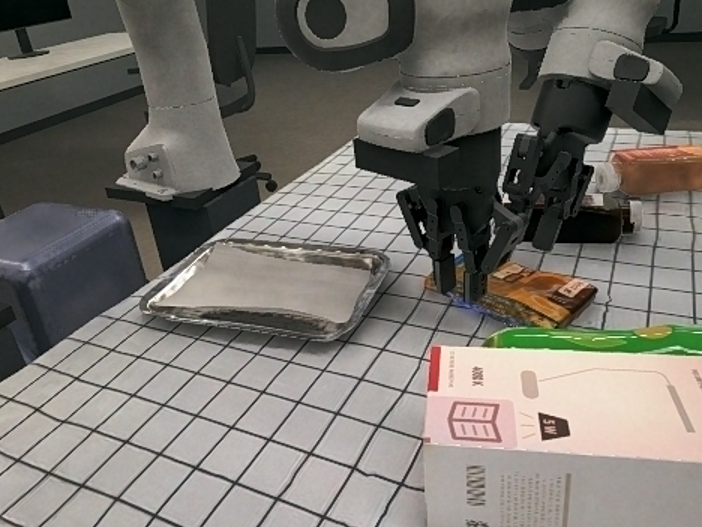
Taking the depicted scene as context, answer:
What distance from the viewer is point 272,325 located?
636 mm

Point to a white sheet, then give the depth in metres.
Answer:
(218, 284), 0.713 metres

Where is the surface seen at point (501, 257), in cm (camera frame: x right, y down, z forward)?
(13.4, -0.5, 54.0)

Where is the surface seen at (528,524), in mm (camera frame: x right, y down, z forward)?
(110, 162, 381)

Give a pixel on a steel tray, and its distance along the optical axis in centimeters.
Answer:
(263, 246), 76.8 centimeters

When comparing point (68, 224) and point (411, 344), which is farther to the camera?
point (68, 224)

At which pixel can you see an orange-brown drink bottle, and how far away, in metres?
[687,176], 0.829 metres

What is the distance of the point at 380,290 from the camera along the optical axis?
26.85 inches

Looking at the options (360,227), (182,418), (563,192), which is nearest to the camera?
(182,418)

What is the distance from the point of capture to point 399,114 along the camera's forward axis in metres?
0.449

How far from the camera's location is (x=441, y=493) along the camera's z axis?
0.381 metres

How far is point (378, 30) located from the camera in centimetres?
43.3

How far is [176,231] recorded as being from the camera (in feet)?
3.364

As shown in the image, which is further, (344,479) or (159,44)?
(159,44)

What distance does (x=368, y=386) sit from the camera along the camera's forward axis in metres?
0.539

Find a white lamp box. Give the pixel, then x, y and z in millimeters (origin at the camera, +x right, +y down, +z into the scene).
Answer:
[620,457], at (150, 108, 342)

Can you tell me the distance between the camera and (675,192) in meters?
0.841

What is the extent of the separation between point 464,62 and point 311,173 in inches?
24.44

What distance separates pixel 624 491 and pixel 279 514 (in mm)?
225

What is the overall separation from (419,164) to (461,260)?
259 millimetres

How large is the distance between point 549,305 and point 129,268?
0.627m
